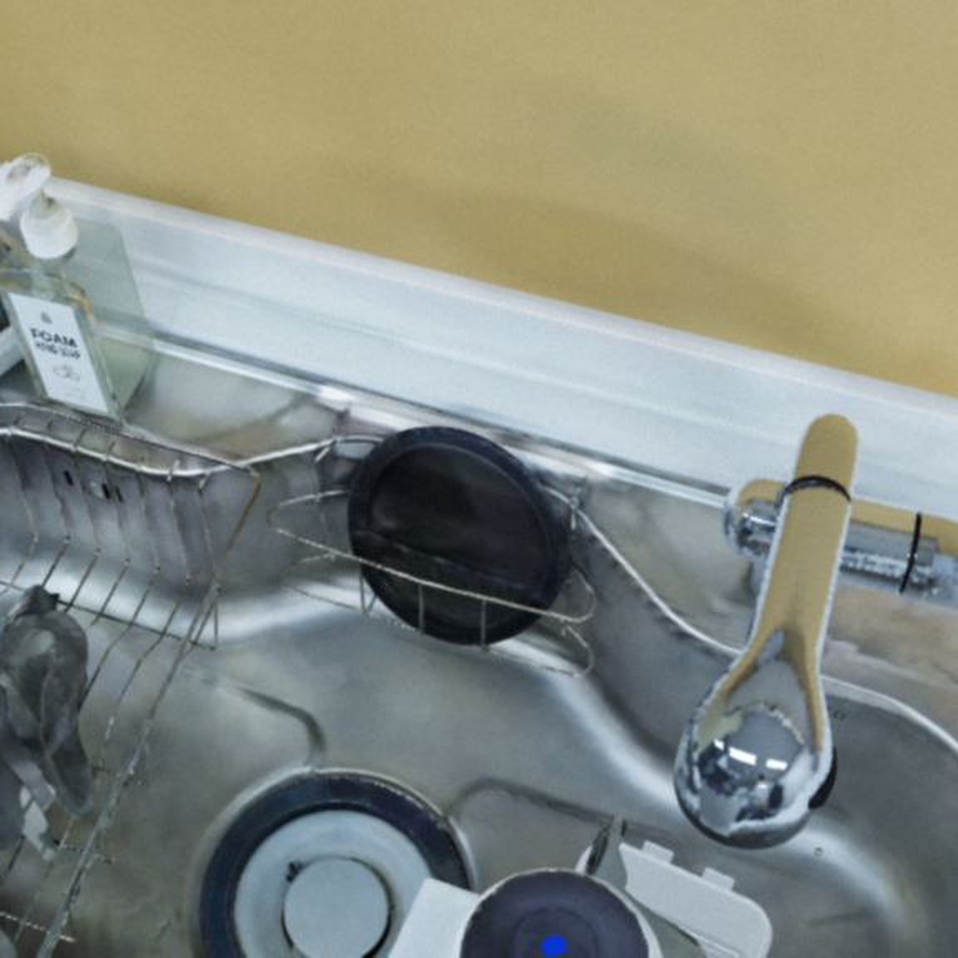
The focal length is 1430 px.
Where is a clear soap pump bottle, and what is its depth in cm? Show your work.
Pixel: (80, 293)
Opposite edges: (20, 348), (142, 306)
Size in the image = sqrt((142 - 20)**2 + (348 - 306)**2) = 129 px
Physical size ~ 8.7 cm
Depth = focal length * physical size / size in the image = 1430 * 8.7 / 129 = 96.4 cm
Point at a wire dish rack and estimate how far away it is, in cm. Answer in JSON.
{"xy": [168, 679], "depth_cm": 88.4}
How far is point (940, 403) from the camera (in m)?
0.86
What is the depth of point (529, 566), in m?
0.95
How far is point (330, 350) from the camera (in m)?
1.01
